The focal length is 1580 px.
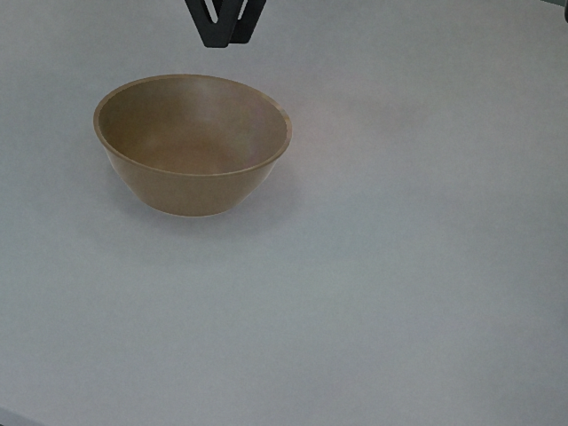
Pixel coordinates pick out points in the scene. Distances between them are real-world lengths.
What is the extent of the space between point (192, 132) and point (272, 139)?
0.191 feet

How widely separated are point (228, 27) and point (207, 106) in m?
0.06

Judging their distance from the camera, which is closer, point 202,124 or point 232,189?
point 232,189

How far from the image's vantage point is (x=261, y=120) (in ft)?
3.19

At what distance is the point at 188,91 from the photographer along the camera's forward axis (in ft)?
3.24

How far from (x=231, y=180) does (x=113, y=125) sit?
0.319 ft

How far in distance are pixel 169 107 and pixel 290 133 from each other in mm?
91

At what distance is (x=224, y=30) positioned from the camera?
0.95 metres

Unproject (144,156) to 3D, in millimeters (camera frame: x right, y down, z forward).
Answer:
(-86, -35, 975)

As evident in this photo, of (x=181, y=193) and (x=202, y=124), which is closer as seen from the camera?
(x=181, y=193)

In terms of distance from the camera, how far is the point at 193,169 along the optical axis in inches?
38.25

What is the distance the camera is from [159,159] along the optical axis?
0.98m

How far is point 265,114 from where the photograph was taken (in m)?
0.97

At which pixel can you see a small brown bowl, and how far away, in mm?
[195, 138], 990 mm

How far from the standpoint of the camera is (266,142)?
966 millimetres

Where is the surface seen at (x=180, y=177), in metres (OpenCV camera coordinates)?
(-0.058, -0.020, 0.892)

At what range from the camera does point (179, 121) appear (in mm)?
989
